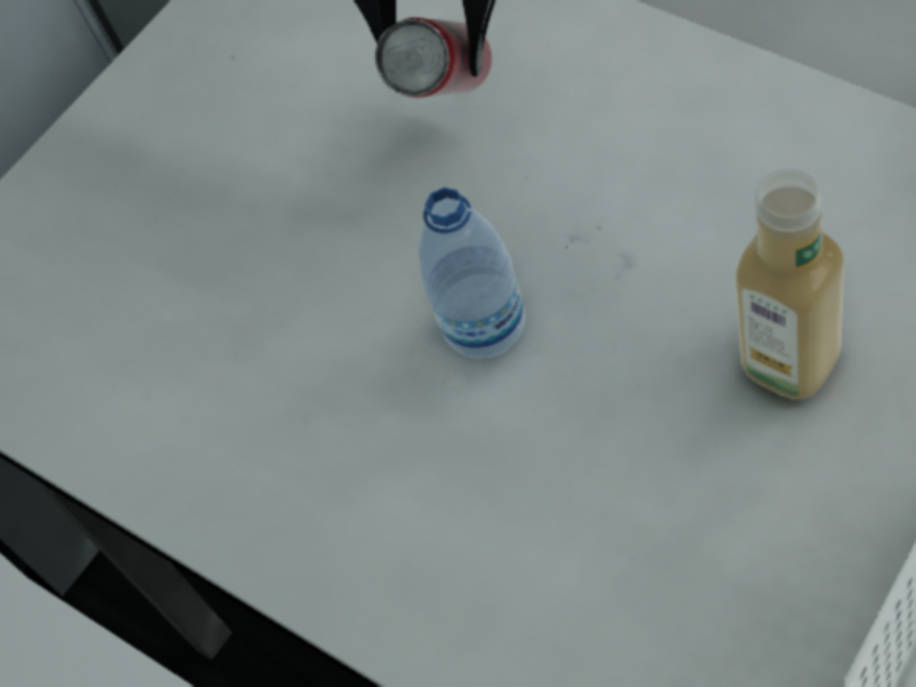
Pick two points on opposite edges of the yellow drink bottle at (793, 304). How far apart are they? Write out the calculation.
Actual size ≈ 7.3 cm
Edges: (738, 304), (842, 304)
Size in the image = 842 − 738 = 104 px
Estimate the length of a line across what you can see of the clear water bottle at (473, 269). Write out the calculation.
Actual size ≈ 6.3 cm
Edges: (424, 286), (510, 258)
Size in the image = √((510 − 424)² + (286 − 258)²) = 90 px
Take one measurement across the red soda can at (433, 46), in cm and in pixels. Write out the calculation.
Actual size ≈ 5.5 cm
Edges: (433, 19), (433, 97)
Size in the image = 97 − 19 = 78 px
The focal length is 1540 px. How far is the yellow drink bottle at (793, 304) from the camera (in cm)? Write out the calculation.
Depth = focal length × actual size / size in the image = 1540 × 7.3 / 104 = 108.1 cm
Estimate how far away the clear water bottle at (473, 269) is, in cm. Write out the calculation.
Depth = focal length × actual size / size in the image = 1540 × 6.3 / 90 = 107.8 cm
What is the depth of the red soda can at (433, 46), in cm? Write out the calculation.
Depth = focal length × actual size / size in the image = 1540 × 5.5 / 78 = 108.6 cm
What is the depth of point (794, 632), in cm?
101.4
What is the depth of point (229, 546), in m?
1.094
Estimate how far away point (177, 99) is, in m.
1.321
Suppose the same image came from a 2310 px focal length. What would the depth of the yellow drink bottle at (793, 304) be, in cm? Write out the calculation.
Depth = focal length × actual size / size in the image = 2310 × 7.3 / 104 = 162.1 cm
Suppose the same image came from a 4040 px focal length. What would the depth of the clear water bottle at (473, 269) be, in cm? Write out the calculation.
Depth = focal length × actual size / size in the image = 4040 × 6.3 / 90 = 282.8 cm
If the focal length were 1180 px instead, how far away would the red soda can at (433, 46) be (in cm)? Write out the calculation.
Depth = focal length × actual size / size in the image = 1180 × 5.5 / 78 = 83.2 cm
